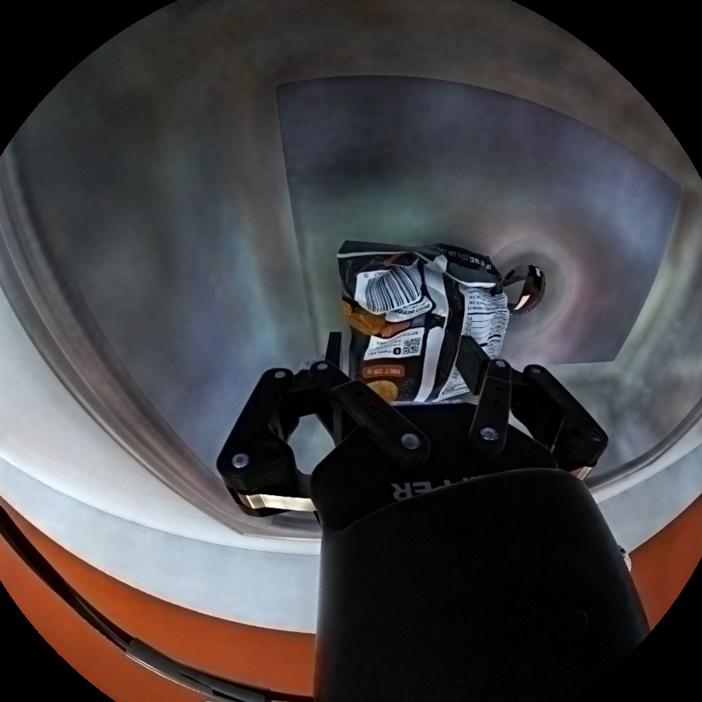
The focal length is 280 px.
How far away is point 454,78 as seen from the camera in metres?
0.09

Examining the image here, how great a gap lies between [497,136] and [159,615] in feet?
1.94

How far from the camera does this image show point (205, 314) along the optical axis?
126 millimetres

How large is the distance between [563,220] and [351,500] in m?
0.20

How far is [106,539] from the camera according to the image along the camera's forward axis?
0.25m

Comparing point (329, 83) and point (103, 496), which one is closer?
point (329, 83)

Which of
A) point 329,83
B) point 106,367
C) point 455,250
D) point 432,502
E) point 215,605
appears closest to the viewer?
point 432,502

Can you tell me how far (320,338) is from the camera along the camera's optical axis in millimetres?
197

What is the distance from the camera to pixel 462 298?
14.2 cm

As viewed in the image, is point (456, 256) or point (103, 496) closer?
point (456, 256)

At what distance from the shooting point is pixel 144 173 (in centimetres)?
7.0

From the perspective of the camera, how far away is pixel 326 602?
3.8cm

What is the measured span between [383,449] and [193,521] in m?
0.22

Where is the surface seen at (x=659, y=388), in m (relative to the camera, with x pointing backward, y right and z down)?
(-0.165, 0.335, 0.032)

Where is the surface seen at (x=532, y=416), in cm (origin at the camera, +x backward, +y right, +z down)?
(-11.7, 9.1, 3.1)

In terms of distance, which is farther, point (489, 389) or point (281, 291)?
point (281, 291)

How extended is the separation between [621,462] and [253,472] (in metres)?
0.33

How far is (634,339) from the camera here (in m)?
0.19

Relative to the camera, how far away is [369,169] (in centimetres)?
12.4

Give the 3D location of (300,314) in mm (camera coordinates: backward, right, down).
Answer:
(-183, -34, -25)

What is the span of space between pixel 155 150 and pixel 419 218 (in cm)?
13.6

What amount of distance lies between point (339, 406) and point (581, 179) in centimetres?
20.2

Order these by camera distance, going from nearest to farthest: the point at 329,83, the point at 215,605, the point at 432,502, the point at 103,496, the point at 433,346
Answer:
the point at 432,502 → the point at 329,83 → the point at 433,346 → the point at 103,496 → the point at 215,605
